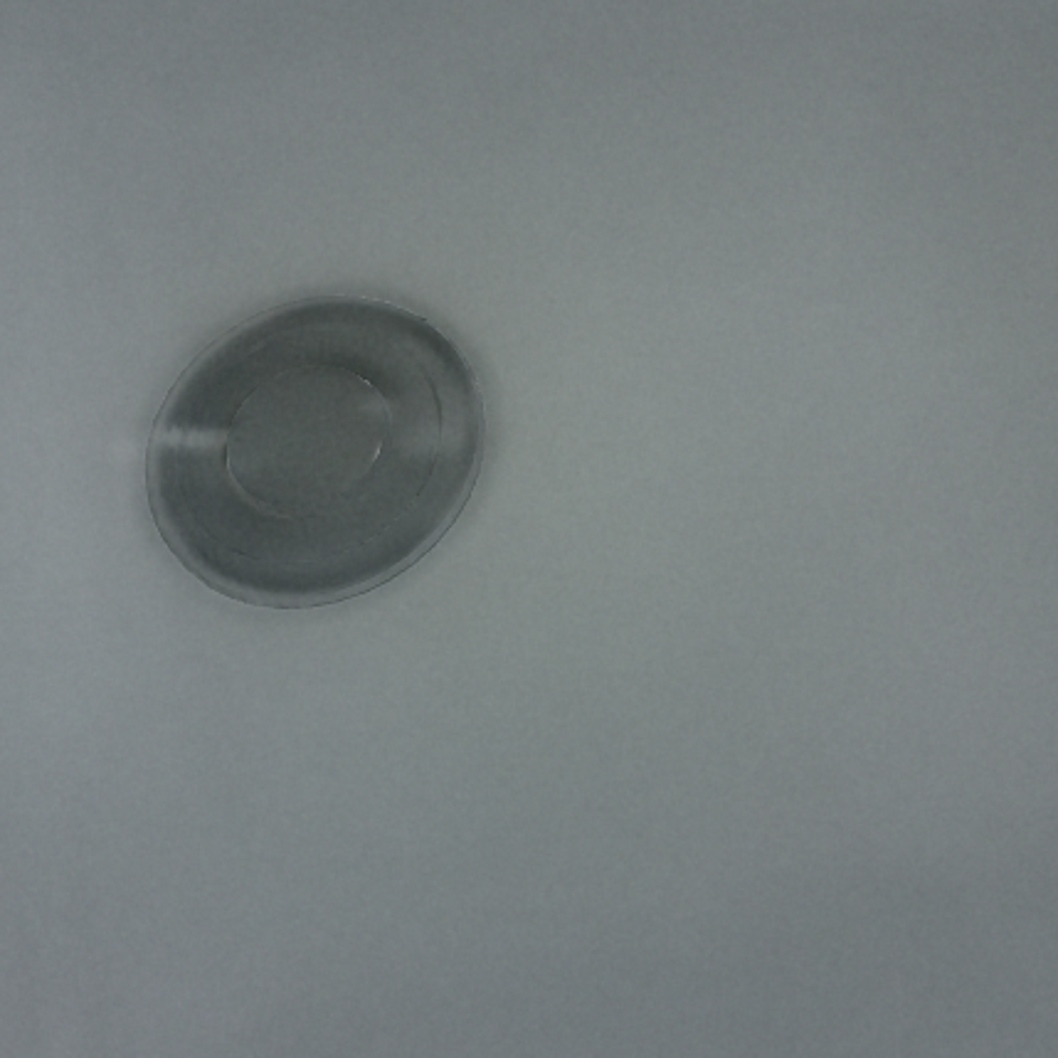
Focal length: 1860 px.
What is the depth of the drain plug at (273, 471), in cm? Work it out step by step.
Actual size ≈ 6.9 cm
Endpoints: (158, 529), (473, 372)
Size in the image = √((473 - 158)² + (529 - 372)²) = 352 px
Distance from the camera = focal length × actual size / size in the image = 1860 × 6.9 / 352 = 36.5 cm
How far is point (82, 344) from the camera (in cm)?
38.4
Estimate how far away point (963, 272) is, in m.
0.35
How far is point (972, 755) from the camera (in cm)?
31.2
